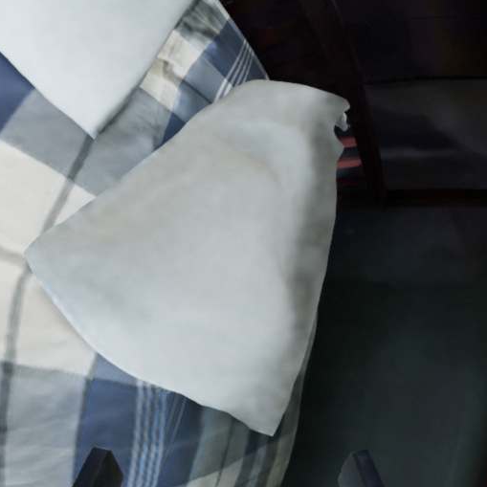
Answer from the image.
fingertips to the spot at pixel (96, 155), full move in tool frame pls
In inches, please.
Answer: left 5.0 in / up 5.3 in / forward 6.6 in
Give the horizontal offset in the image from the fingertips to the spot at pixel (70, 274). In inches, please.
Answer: left 2.6 in
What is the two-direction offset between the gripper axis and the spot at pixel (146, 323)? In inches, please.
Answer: left 1.8 in / up 1.0 in
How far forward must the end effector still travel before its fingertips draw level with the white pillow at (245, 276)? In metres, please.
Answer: about 0.118 m
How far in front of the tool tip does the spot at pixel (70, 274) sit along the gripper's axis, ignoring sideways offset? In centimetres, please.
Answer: about 2.7 cm
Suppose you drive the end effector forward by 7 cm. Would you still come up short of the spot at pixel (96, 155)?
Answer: yep
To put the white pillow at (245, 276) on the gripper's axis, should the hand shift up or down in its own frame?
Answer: up
